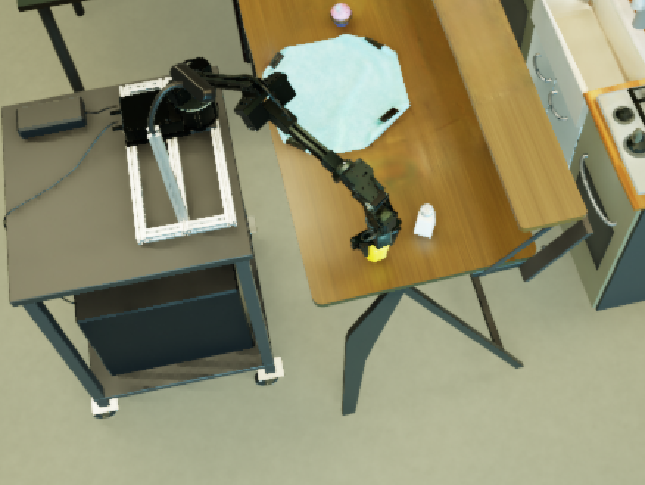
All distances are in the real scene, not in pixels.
Prompt: Let me check the distance from the spot at pixel (329, 204) to the spot at pixel (358, 19). Answer in a sentence.
Response: As the crow flies, the spot at pixel (329, 204) to the spot at pixel (358, 19) is 0.48 m.

Prompt: the depth at the spot at pixel (358, 19)? Answer in a sentence.
Response: The range from the camera to the spot at pixel (358, 19) is 2.16 m.

Prompt: Estimate the real-world distance between the spot at pixel (27, 213) and the spot at pixel (27, 146). Answer in a sentence.
Response: The actual distance between the spot at pixel (27, 213) and the spot at pixel (27, 146) is close to 0.16 m.

